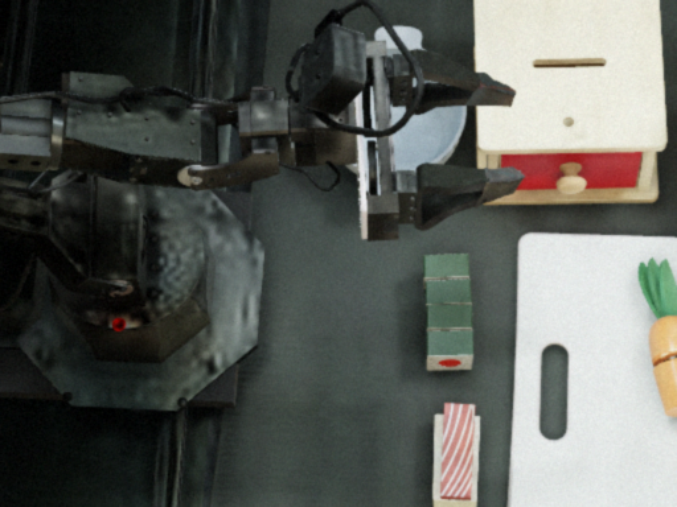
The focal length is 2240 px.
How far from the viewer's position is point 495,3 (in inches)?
71.54

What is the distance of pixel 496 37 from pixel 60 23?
401 millimetres

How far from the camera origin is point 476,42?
1.804 meters

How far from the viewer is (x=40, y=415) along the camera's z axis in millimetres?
1818

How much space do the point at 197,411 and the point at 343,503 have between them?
0.142m

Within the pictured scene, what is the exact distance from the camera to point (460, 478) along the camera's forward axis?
1744 mm

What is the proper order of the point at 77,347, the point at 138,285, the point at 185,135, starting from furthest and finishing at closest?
the point at 77,347, the point at 138,285, the point at 185,135

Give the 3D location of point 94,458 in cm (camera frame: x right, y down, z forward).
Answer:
(-19.7, 16.6, 180.1)

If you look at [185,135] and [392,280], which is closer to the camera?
[185,135]

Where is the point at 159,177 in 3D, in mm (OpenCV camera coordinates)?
(-126, -54, 1575)

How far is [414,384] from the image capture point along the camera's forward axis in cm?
181.1

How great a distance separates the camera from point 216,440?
1802 mm

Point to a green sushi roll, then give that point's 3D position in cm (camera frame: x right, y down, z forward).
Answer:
(440, 289), at (8.3, 2.9, 180.2)

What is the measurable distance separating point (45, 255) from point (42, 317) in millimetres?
150

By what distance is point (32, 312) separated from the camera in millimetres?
1796

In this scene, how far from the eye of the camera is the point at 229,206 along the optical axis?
1851mm

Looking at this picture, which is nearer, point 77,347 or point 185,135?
point 185,135

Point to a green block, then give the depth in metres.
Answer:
[439,314], 1.793 metres

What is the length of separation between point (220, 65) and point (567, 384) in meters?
0.414

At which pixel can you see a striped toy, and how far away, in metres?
(456, 420), 1.762 metres
